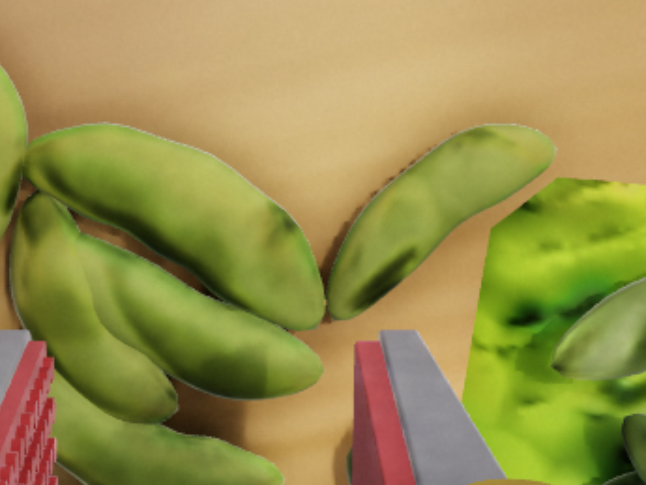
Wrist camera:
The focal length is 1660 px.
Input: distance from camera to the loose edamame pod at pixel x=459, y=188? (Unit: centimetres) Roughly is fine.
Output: 24 centimeters
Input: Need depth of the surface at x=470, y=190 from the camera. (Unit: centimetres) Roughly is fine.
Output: 24 centimeters
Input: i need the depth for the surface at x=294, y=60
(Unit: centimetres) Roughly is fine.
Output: 24 centimeters
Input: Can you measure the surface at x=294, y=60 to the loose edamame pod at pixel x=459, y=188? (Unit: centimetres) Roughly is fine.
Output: 3 centimeters
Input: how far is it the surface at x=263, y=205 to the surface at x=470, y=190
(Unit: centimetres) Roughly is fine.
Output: 3 centimeters
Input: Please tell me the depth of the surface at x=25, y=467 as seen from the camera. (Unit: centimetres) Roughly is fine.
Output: 18 centimeters
